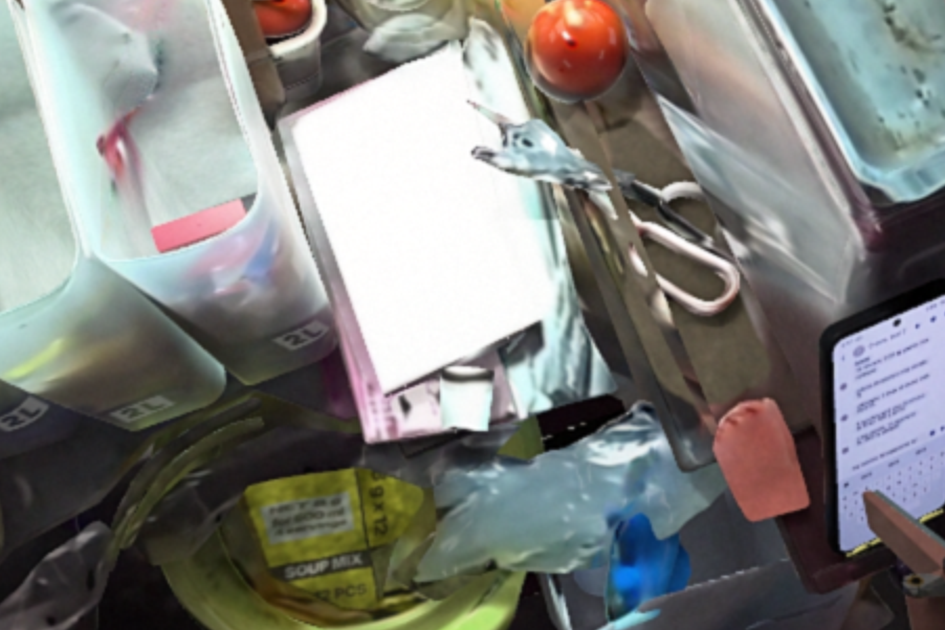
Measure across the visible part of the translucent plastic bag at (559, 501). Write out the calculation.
True span ≈ 7.7 cm
Edge pixels: (541, 454), (585, 568)
Apparent span = √((585 - 541)² + (568 - 454)²) = 122 px
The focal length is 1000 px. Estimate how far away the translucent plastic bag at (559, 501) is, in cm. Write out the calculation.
Distance from the camera = focal length × true span / apparent span = 1000 × 7.7 / 122 = 63.1 cm
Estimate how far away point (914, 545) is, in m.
0.42
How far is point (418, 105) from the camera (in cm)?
64.8
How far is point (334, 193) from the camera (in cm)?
63.0
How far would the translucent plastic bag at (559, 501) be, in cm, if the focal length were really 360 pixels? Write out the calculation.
Distance from the camera = focal length × true span / apparent span = 360 × 7.7 / 122 = 22.7 cm
